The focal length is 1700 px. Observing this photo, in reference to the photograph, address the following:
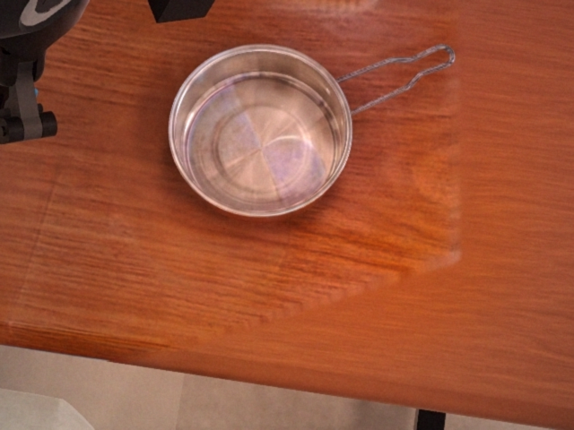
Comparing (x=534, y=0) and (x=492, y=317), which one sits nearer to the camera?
(x=492, y=317)

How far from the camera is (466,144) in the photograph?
94.0 cm

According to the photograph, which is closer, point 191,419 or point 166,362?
point 166,362

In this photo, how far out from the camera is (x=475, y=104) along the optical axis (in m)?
0.95

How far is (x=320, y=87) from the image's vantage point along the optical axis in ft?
3.07

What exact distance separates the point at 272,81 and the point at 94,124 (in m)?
0.10

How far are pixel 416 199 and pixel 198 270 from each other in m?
0.13

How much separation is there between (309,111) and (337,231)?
0.07 meters

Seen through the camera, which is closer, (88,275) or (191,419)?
(88,275)

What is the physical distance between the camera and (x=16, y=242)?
92.1cm

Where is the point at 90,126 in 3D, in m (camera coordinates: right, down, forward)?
(-0.109, -0.049, 0.942)

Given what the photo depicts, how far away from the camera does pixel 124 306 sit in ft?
2.98

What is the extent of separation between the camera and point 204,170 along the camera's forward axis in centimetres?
93.4

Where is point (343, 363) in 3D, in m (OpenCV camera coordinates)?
(0.030, 0.079, 0.901)

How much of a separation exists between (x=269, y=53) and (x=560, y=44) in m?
0.17

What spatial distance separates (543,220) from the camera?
927 millimetres

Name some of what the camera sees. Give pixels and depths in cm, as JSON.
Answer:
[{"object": "silver metal pan", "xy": [289, 128], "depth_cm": 94.1}]

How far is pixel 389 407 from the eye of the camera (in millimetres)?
1533
